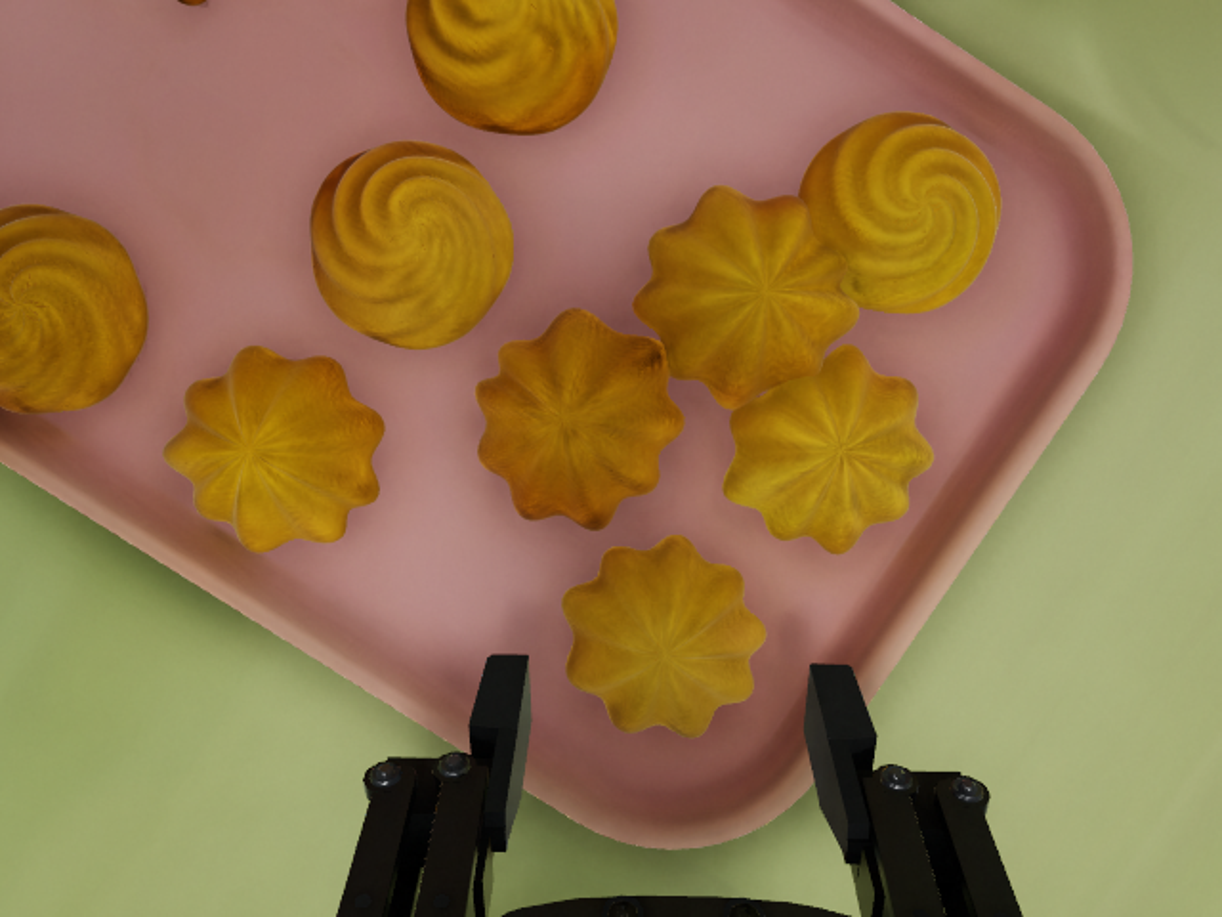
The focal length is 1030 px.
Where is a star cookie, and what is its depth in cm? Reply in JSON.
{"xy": [262, 453], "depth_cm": 20.1}
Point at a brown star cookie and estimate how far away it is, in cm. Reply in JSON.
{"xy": [602, 404], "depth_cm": 20.1}
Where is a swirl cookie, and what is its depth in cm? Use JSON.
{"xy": [417, 276], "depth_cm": 20.0}
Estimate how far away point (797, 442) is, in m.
0.202
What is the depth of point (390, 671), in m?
0.216
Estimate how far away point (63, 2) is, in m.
0.209
